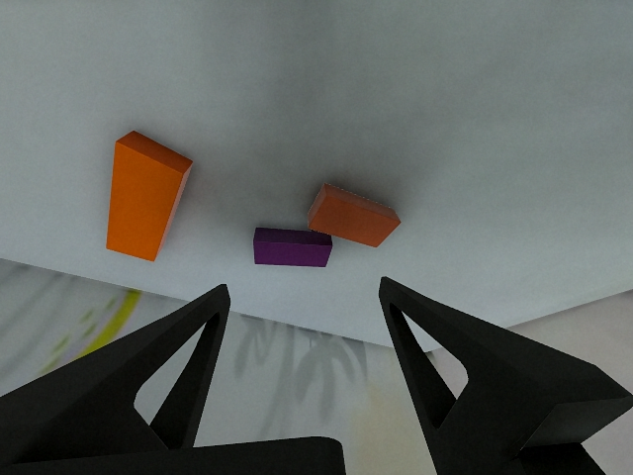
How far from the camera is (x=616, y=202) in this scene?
0.529 feet

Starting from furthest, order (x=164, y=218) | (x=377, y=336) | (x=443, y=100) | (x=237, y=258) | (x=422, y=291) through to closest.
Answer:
1. (x=377, y=336)
2. (x=422, y=291)
3. (x=237, y=258)
4. (x=164, y=218)
5. (x=443, y=100)

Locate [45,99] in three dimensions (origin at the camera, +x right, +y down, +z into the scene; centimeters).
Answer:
(-12.0, -6.1, 9.0)

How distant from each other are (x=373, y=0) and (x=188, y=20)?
0.070 meters

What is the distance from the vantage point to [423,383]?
8.5cm

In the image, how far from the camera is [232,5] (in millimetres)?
75

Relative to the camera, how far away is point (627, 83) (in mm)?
102

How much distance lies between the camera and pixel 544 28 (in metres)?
0.085

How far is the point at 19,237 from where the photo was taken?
143mm

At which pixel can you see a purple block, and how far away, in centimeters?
[268,239], 14.5 centimeters

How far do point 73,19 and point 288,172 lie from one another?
0.096 m

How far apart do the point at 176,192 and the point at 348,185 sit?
100 mm

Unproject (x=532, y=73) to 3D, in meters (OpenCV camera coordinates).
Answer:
(0.103, -0.078, 0.096)

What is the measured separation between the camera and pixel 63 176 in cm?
11.5

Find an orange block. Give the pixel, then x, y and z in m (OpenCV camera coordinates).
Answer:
[148,204], at (-0.095, -0.019, 0.114)

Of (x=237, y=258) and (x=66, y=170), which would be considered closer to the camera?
(x=66, y=170)

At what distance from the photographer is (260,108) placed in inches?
3.87

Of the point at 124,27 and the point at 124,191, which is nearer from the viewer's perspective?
the point at 124,27

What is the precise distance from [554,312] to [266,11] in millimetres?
520
